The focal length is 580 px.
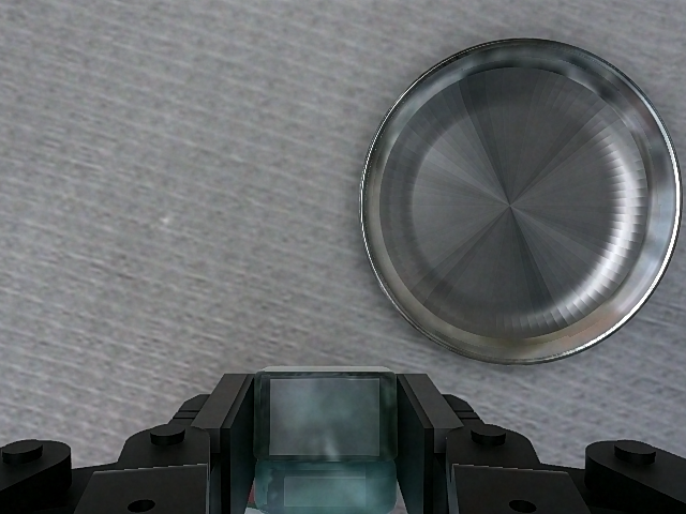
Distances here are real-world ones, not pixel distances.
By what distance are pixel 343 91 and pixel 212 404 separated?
0.595 ft

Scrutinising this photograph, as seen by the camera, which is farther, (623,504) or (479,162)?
(479,162)

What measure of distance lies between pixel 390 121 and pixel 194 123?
8.5cm

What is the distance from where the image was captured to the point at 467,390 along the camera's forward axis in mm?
265

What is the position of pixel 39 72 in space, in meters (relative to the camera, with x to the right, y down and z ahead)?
(-0.131, -0.080, 0.244)

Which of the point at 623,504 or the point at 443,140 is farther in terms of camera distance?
the point at 443,140

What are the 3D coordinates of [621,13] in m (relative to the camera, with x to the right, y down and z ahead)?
(0.122, -0.107, 0.259)

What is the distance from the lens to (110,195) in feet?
0.819

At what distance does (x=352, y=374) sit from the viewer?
12.1cm

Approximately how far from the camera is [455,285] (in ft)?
0.852

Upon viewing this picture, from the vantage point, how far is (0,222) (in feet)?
0.812

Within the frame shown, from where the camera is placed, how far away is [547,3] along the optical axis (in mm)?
257

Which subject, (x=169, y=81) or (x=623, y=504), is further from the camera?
(x=169, y=81)

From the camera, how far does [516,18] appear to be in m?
0.256

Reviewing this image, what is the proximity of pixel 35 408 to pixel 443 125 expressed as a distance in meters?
0.220

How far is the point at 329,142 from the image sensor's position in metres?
0.254

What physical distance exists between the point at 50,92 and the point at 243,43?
0.282ft
